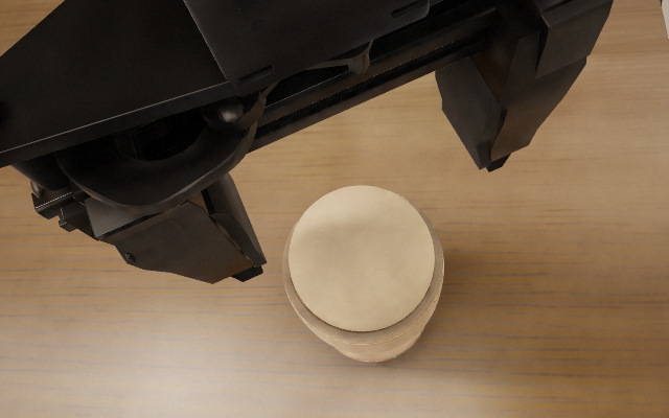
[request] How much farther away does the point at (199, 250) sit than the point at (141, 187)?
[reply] 2.7 centimeters.
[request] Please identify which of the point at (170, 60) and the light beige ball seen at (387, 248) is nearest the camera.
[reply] The point at (170, 60).
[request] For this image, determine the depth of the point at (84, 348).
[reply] 23.5 centimeters.
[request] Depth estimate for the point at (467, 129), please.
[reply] 12.8 centimeters.
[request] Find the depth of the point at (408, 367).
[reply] 21.9 centimeters.
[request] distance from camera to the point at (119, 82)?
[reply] 7.9 centimeters.
